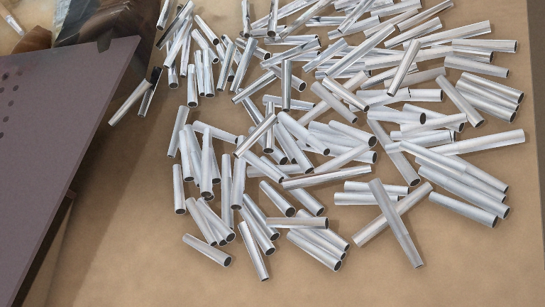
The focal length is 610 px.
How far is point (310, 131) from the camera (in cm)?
43.6
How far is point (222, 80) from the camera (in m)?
0.482
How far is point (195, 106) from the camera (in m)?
0.499
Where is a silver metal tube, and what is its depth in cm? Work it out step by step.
Pixel: (303, 232)
Edge pixels: (289, 240), (308, 213)
Span in pixels = √((308 − 289)² + (240 − 213)²) = 33 px
True span ≈ 2.2 cm
Depth = focal length × true span / span in pixels = 610 × 2.2 / 33 = 40.7 cm
